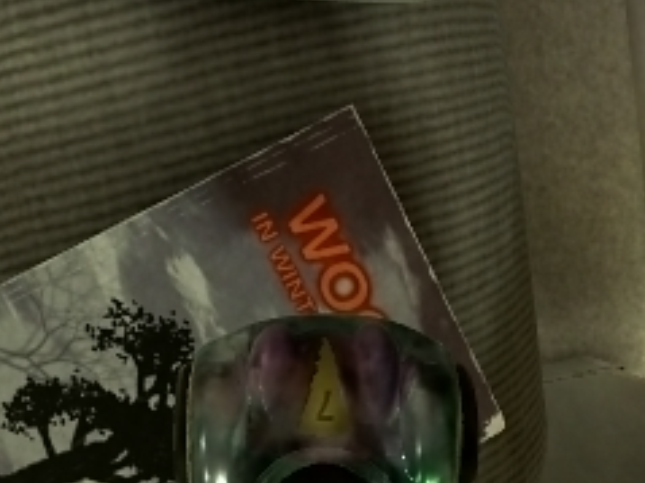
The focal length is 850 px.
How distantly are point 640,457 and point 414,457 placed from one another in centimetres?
50.2

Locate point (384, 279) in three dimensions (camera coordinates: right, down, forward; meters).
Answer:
(0.018, 0.012, 0.250)

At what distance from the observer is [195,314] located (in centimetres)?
24.8

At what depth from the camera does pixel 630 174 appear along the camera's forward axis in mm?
1002

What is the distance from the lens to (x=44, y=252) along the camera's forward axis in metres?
0.276

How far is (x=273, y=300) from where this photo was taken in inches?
9.79

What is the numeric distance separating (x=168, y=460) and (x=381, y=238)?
0.299 ft

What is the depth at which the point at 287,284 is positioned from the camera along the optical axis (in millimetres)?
249

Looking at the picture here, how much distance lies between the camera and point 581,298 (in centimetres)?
99.4

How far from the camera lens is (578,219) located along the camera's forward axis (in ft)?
3.265

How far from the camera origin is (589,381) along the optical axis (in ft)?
2.853

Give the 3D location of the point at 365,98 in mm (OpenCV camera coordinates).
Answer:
(14, -46, 286)

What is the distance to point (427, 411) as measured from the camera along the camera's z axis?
158mm

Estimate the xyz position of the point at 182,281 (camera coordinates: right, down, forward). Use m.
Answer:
(-0.041, 0.012, 0.247)
